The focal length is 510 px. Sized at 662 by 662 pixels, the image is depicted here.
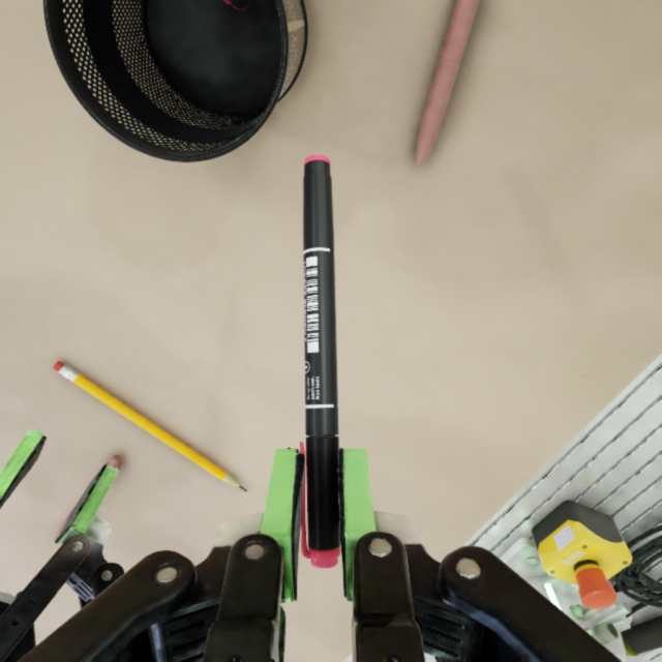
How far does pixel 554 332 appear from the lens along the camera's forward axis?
1.136 feet

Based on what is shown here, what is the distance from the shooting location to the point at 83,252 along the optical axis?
32.5 cm

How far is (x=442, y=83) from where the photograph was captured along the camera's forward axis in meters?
0.26

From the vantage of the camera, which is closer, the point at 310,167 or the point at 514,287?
the point at 310,167

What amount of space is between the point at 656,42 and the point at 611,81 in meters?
0.02

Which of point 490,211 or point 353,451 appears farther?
point 490,211

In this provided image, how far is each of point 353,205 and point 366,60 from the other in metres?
0.08

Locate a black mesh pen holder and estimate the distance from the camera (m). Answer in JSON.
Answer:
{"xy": [253, 49], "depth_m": 0.259}

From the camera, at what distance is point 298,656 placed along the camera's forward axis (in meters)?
0.59

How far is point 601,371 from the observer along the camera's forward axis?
1.189 feet

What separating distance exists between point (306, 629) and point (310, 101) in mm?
533

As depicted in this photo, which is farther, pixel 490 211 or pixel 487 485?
pixel 487 485

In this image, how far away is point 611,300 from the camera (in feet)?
1.09

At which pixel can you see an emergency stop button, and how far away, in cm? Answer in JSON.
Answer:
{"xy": [587, 553], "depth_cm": 59.0}

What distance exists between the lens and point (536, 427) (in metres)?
0.39

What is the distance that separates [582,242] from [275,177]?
19.0 cm

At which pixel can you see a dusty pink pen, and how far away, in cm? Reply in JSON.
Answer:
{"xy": [427, 139], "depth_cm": 27.3}

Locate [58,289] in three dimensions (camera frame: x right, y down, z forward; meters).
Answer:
(-0.182, -0.028, 0.339)

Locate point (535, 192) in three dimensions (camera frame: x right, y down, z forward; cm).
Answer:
(11.9, -8.0, 29.6)

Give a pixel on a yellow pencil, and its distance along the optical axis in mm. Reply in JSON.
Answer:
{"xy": [166, 439], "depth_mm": 401}

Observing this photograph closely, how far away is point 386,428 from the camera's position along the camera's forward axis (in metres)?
0.40
